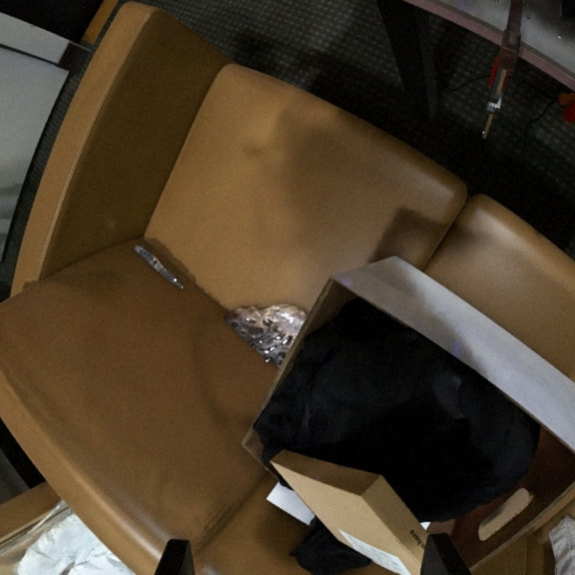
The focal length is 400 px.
fingertip distance (the flat brown cardboard box at (323, 488)):
25 cm
jaw tip to point (472, 357) distance:
35 cm
point (485, 431) side-to-side offset from the gripper axis:
20 cm right
left or right from the fingertips to point (443, 455):
right
point (443, 455) approach depth from the jaw tips:
27 cm
